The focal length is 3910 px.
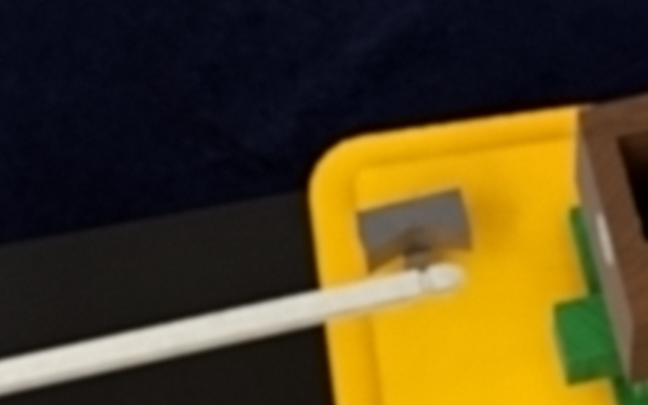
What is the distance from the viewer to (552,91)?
5.839 ft

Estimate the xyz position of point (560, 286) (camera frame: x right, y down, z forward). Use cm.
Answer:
(9.8, 3.5, 161.7)

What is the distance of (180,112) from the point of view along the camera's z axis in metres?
1.784

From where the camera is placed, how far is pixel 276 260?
1.752 meters

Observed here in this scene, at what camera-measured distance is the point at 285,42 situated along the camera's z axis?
179.6 centimetres

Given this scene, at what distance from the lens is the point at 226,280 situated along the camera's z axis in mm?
1749

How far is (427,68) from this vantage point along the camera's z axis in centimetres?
178.7

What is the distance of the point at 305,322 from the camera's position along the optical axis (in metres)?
1.473

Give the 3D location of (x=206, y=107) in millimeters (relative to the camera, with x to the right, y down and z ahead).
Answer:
(-54, -43, 1785)

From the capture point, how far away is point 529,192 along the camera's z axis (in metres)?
1.633

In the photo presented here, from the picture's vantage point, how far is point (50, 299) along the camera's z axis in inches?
68.87
